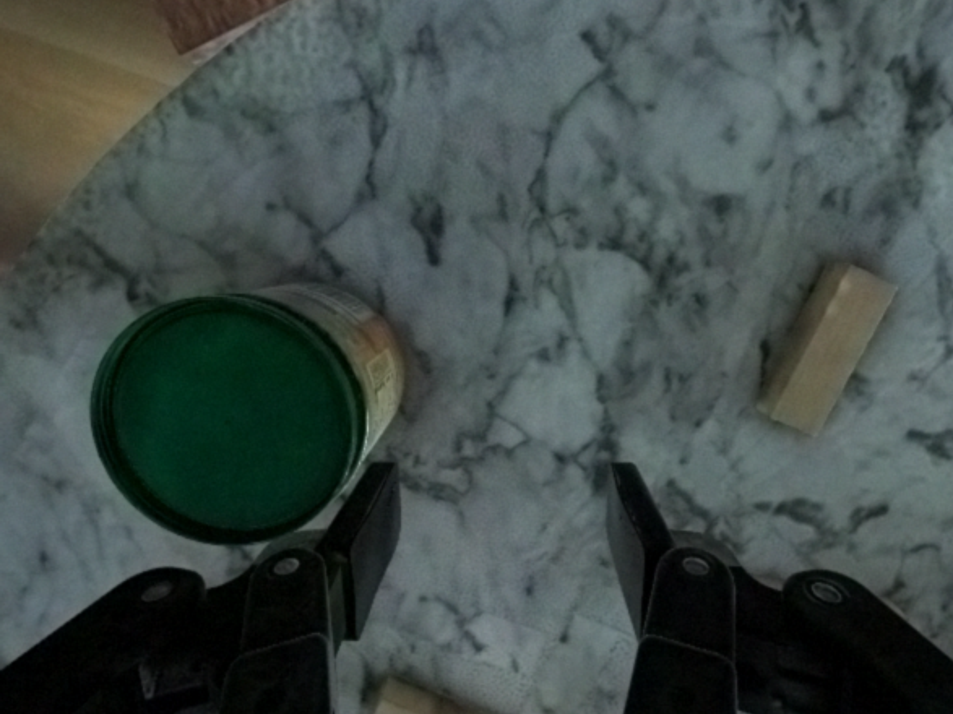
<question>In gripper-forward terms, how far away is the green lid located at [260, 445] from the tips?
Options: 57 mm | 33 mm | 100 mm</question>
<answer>33 mm</answer>
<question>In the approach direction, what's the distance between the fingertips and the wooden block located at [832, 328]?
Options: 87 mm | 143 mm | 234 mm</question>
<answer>87 mm</answer>
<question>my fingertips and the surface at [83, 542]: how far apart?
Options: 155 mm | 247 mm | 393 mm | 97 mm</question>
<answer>247 mm</answer>
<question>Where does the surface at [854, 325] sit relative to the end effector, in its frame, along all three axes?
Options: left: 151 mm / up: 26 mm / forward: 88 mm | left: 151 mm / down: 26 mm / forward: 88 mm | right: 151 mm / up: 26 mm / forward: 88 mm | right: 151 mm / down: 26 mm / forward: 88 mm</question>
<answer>right: 151 mm / up: 26 mm / forward: 88 mm</answer>
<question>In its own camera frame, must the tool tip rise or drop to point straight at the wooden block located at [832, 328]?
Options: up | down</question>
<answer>up</answer>
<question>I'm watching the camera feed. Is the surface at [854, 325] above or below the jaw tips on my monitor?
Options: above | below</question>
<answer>above</answer>
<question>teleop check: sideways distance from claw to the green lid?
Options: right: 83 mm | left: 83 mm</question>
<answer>left: 83 mm</answer>
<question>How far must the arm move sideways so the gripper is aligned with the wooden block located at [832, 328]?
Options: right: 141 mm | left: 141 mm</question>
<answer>right: 141 mm</answer>
